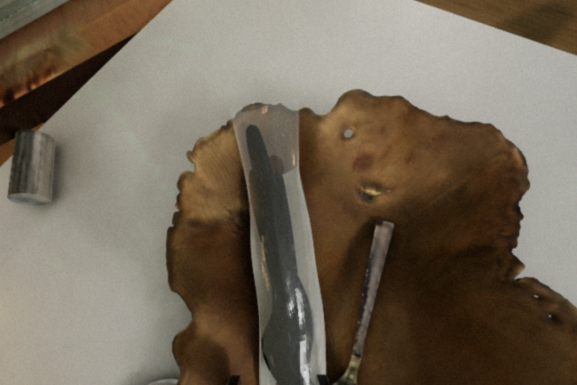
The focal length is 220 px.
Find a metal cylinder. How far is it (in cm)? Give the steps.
Pixel: (27, 142)
Edges: (28, 205), (37, 130)
Span in pixels = √((37 - 28)² + (205 - 130)²) = 76 px
Real span ≈ 8.6 cm
Depth = focal length · real span / span in pixels = 220 · 8.6 / 76 = 24.9 cm
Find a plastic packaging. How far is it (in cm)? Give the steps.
Pixel: (280, 236)
Edges: (253, 276), (316, 271)
Span in pixels = √((316 - 253)² + (276 - 271)²) = 63 px
Real span ≈ 4.2 cm
Depth = focal length · real span / span in pixels = 220 · 4.2 / 63 = 14.7 cm
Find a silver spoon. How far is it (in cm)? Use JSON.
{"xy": [381, 236], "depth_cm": 16.2}
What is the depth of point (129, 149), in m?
0.255
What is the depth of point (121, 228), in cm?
23.0
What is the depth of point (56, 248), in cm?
23.9
